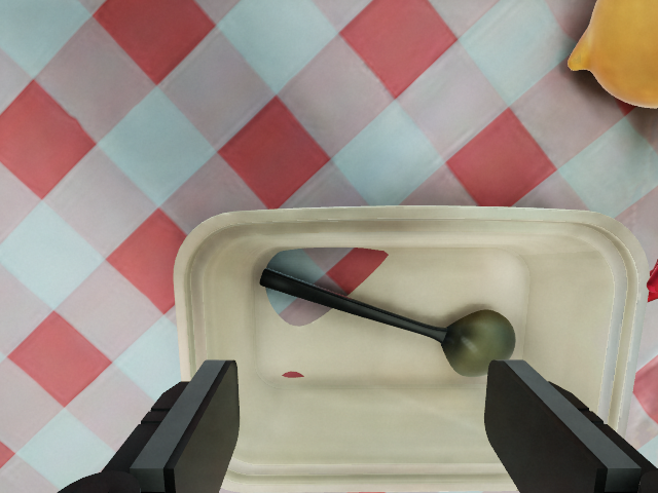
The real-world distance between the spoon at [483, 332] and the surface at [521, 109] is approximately 10.8 cm.
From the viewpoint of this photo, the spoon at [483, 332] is 18.4 cm away.
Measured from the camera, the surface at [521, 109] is 17.9 cm away.
